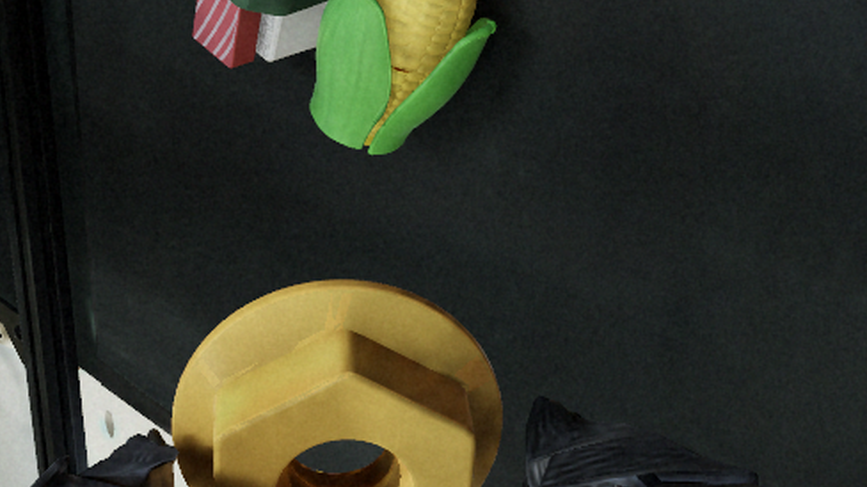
Q: How far is the toy corn at <343, 31> from my fingertips?
A: 27.1 cm
